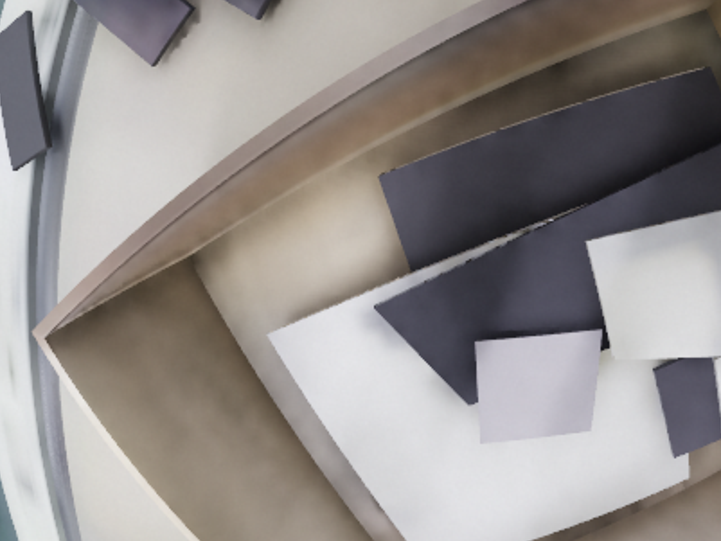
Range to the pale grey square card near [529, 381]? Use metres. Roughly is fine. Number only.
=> 0.14
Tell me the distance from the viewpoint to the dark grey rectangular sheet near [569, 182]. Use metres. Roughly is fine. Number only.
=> 0.13
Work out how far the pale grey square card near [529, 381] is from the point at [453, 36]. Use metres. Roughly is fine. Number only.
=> 0.11
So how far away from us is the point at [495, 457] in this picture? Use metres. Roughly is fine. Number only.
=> 0.15
